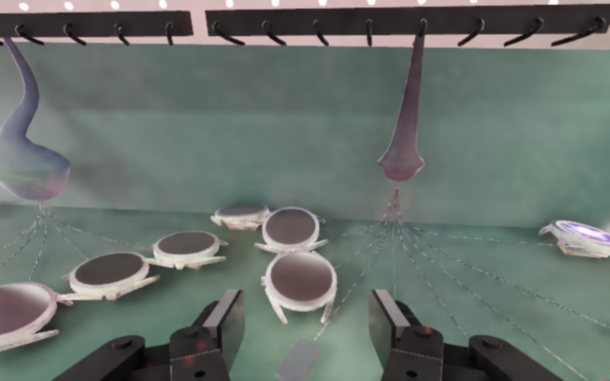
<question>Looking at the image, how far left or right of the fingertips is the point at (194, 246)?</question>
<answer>Left: 8.2 centimetres.</answer>
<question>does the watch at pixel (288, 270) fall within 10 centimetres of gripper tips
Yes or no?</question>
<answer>Yes.</answer>
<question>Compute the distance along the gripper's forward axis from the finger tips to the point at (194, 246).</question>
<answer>9.4 centimetres.</answer>
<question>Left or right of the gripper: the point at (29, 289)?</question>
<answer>Left.</answer>
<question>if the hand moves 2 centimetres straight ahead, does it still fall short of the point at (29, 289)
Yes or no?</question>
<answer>Yes.</answer>
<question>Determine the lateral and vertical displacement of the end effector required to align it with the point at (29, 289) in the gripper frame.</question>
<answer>Left: 17.4 centimetres, then down: 1.1 centimetres.</answer>
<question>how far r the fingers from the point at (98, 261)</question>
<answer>16.6 centimetres.</answer>
